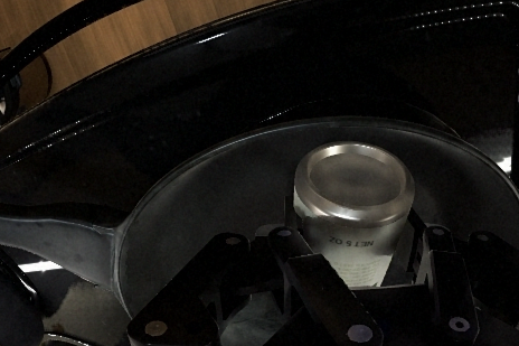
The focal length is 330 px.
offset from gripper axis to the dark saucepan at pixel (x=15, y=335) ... Left by 33 cm, down by 18 cm
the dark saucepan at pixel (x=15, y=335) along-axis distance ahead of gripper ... 2 cm
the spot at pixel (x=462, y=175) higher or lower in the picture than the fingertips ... Higher
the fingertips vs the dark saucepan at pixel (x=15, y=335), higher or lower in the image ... Higher
